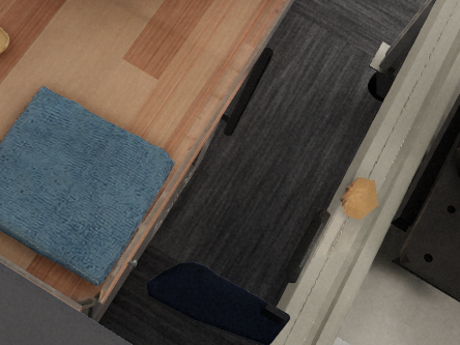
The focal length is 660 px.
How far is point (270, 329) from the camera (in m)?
0.43
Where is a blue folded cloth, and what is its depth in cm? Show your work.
Location: (51, 181)
Opposite edges: (0, 140), (138, 224)
Apparent size = √((138 − 0)² + (224 − 140)²) = 162 px
Physical size ≈ 11.0 cm
Depth = focal length × physical size / apparent size = 660 × 11.0 / 162 = 44.8 cm
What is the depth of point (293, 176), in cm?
105.5
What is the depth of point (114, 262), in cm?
43.4
